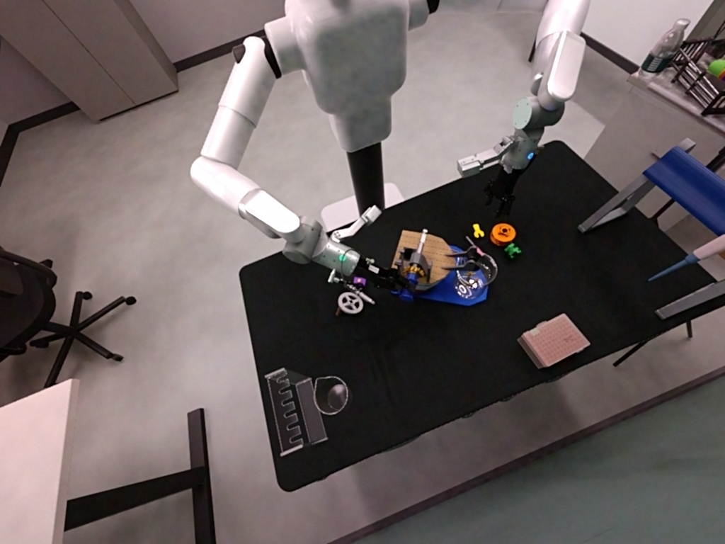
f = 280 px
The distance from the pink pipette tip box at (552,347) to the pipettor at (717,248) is 13.7 inches.
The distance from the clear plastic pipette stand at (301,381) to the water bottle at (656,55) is 69.3 inches.
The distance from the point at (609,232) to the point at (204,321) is 76.7 inches.
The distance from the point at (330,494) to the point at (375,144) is 57.1 inches.
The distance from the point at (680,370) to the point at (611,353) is 40.8 inches.
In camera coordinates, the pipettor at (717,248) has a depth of 21.7 inches.
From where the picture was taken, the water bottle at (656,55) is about 43.6 inches away.
